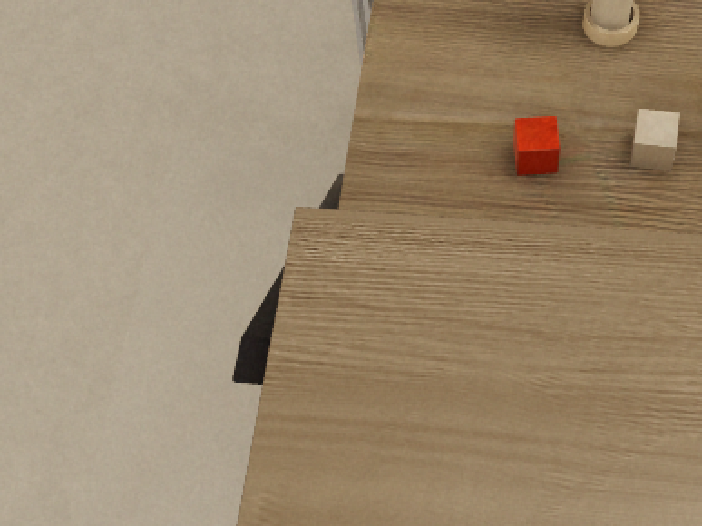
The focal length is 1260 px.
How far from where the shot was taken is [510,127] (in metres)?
0.91

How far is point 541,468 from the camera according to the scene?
642 millimetres

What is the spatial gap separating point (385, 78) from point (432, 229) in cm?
25.4

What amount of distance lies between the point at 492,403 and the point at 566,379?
0.04 metres

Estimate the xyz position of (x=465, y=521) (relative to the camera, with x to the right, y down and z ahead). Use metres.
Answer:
(0.058, 0.131, 0.633)

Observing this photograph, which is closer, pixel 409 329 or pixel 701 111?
pixel 409 329

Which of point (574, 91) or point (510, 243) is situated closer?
point (510, 243)

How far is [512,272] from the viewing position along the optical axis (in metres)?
0.70

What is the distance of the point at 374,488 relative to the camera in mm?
646

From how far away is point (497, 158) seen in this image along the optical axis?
89.8cm

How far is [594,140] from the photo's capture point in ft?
2.95

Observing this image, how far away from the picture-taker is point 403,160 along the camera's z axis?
2.969 feet

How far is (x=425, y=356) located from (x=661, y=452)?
135 millimetres

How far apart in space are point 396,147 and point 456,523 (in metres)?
0.35

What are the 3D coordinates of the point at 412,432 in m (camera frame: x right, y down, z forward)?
(0.032, 0.089, 0.659)

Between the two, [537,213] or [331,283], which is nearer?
[331,283]

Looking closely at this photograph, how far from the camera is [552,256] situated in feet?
2.31
